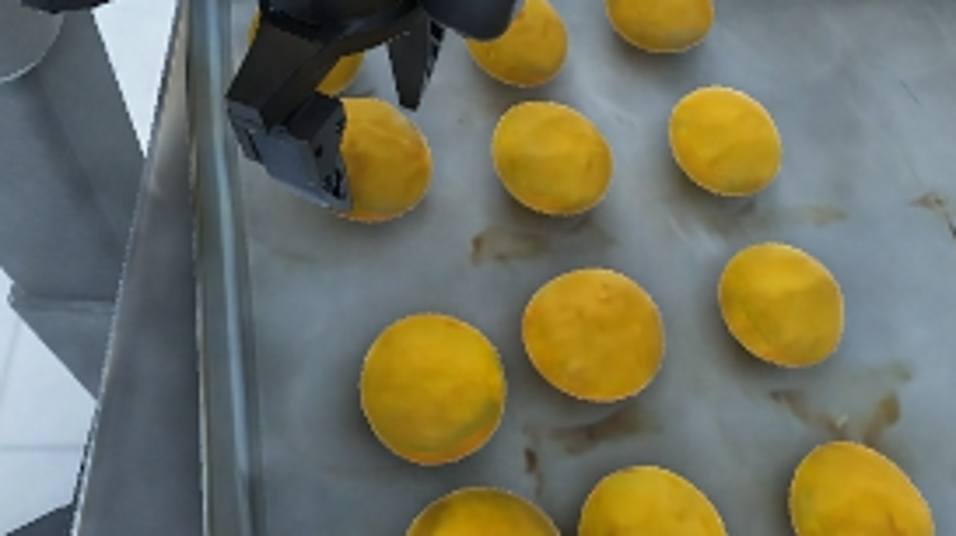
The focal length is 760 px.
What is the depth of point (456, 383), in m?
0.340
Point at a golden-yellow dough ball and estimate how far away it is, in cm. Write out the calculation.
Pixel: (432, 394)
Edge pixels: (432, 316), (432, 465)
Span in pixels = 465 - 316 = 149 px
Actual span ≈ 6.8 cm
Distance from the camera = focal length · actual span / span in pixels = 760 · 6.8 / 149 = 34.7 cm
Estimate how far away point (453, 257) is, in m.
0.411
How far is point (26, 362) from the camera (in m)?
1.200
